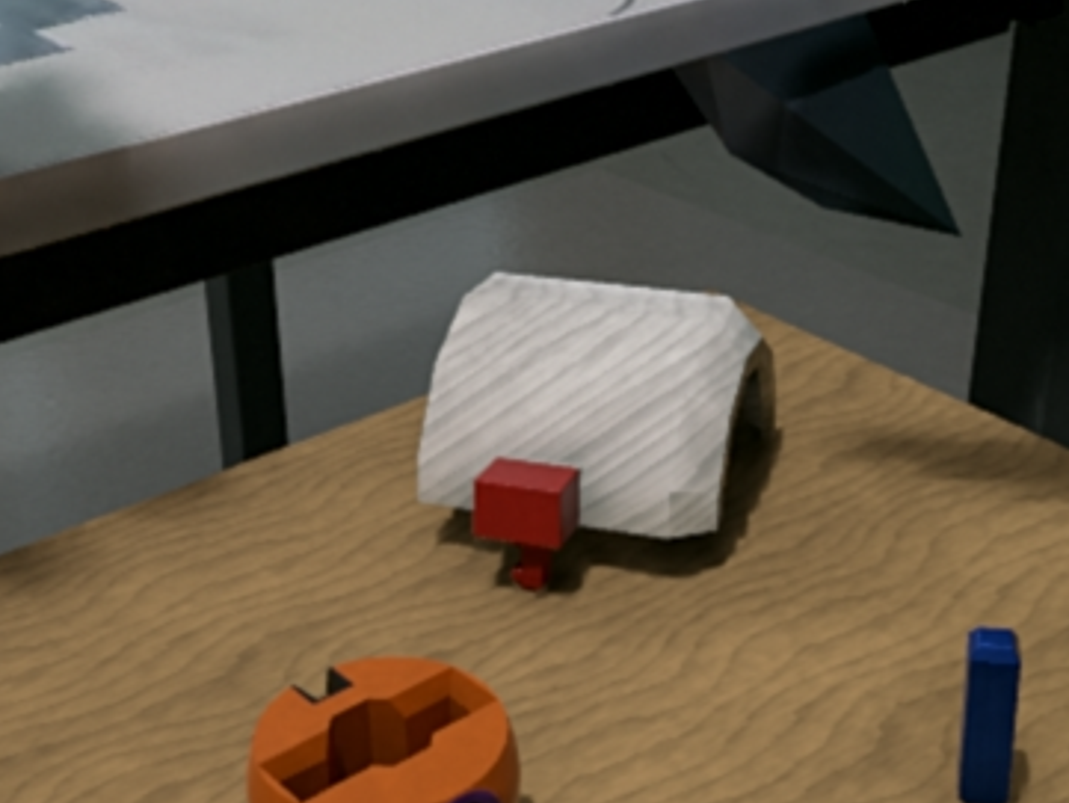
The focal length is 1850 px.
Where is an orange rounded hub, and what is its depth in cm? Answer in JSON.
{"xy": [380, 780], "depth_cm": 30.8}
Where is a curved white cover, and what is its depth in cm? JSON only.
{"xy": [590, 442], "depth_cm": 40.8}
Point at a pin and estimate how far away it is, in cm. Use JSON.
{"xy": [993, 653], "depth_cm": 32.5}
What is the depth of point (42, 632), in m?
0.40
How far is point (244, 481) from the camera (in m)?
0.46
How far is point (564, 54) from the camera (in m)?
0.49
